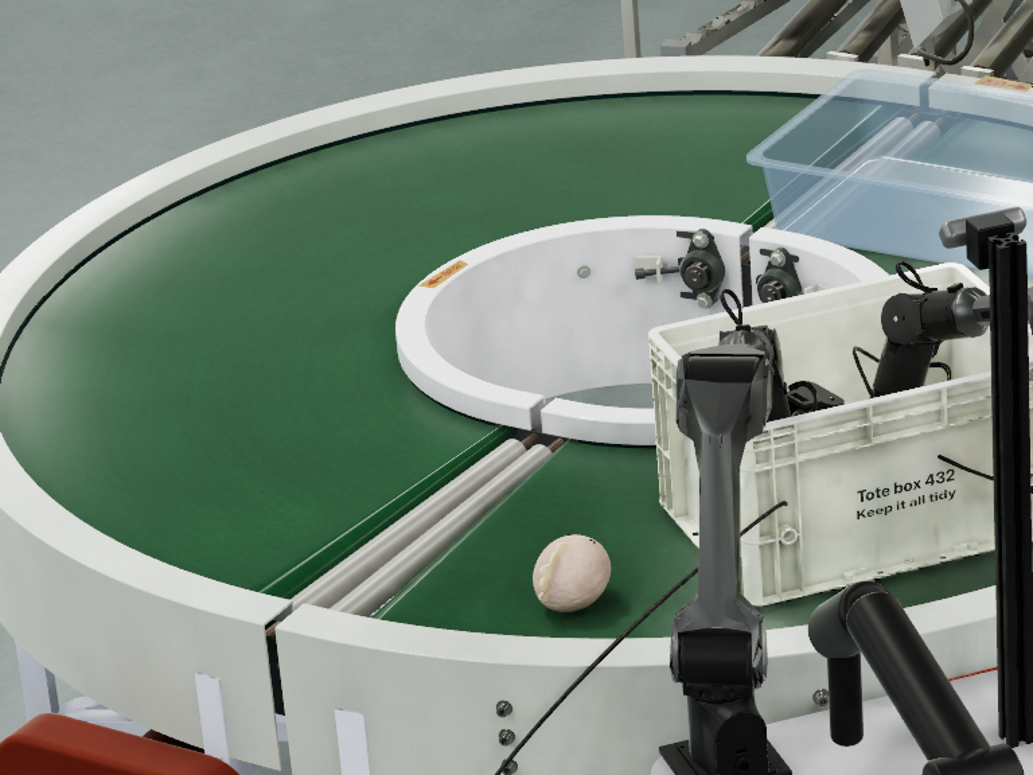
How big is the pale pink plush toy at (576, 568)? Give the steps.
True size ~ 9.4 cm
Opposite edges: (542, 603), (600, 545)
Size in pixels = sqrt((600 - 542)**2 + (603 - 545)**2) = 82 px
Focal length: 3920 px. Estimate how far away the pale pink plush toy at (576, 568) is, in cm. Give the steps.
Distance from the camera = focal length * true size / size in pixels = 3920 * 9.4 / 82 = 449.4 cm
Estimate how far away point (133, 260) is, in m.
5.388
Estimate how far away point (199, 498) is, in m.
4.735
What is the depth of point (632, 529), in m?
4.581
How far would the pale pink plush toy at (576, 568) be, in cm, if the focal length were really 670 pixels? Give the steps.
Distance from the camera = focal length * true size / size in pixels = 670 * 9.4 / 82 = 76.8 cm
